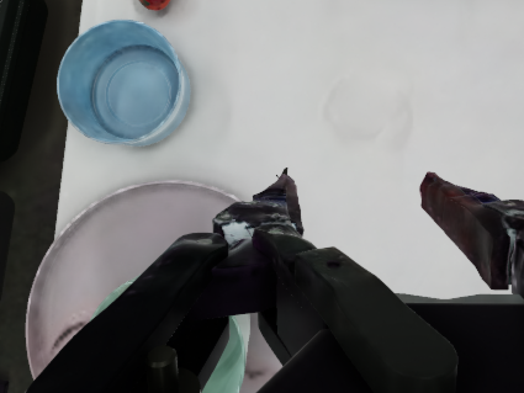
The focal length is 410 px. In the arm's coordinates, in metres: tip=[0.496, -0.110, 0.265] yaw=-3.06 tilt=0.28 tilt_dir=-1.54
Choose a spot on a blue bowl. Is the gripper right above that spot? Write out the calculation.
Blue bowl: pixel (123, 60)
Where the gripper would land: (320, 177)
Gap right in the image: about -0.198 m
Gap up in the image: about 0.122 m
Image right, in the arm's axes = (cos(yaw), sin(yaw)) = (cos(-3.06), sin(-3.06)) = (-0.997, -0.082)
Image up, in the arm's axes = (-sin(yaw), cos(yaw)) = (0.082, -0.997)
Move = gap right * image right + gap up * image up = -0.198 * (-0.997, -0.082) + 0.122 * (0.082, -0.997) = (0.207, -0.105) m
Goal = tip + move = (0.496, -0.110) + (0.207, -0.105) = (0.703, -0.215) m
Length of the move = sqrt(0.207^2 + (-0.105)^2) = 0.232 m
Lined up (within 0.02 m)? 0.232 >= 0.02, so no
